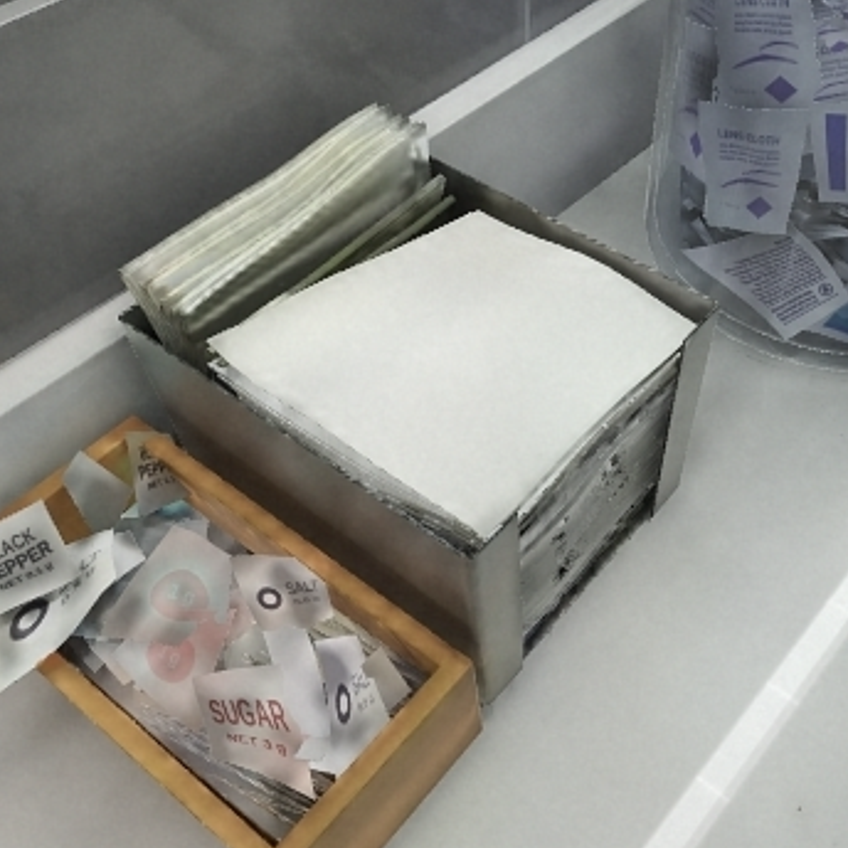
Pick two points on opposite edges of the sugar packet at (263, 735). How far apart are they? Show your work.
Actual size ≈ 2.8 cm
Edges: (210, 750), (298, 726)
Size in the image = √((298 − 210)² + (750 − 726)²) = 91 px
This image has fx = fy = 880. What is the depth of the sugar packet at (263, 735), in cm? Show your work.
Depth = focal length × actual size ÷ size in the image = 880 × 2.8 ÷ 91 = 27.1 cm
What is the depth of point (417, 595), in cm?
30.7
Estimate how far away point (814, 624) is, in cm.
36.9
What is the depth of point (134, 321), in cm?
31.7
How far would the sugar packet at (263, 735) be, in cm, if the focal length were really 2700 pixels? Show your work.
Depth = focal length × actual size ÷ size in the image = 2700 × 2.8 ÷ 91 = 83.1 cm
